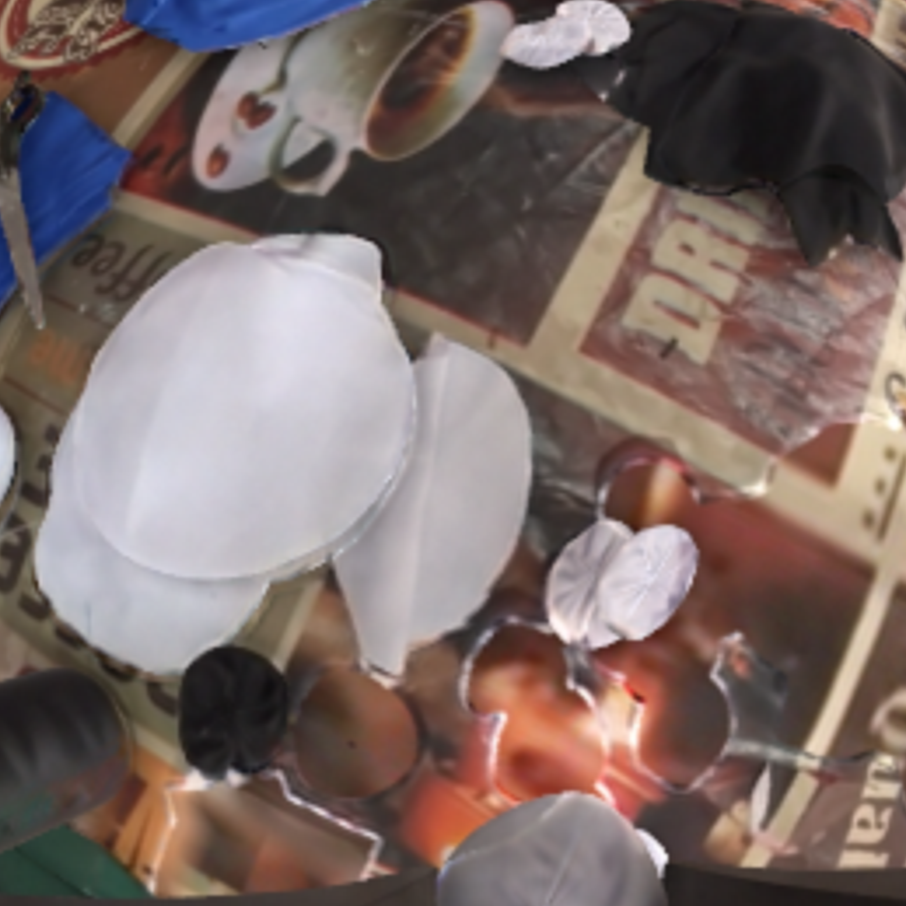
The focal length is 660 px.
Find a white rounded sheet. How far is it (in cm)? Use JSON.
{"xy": [470, 459], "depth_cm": 19.0}
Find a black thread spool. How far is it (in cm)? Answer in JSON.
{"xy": [54, 767], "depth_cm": 13.8}
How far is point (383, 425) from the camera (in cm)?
18.5
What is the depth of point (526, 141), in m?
0.201
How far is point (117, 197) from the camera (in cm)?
19.8
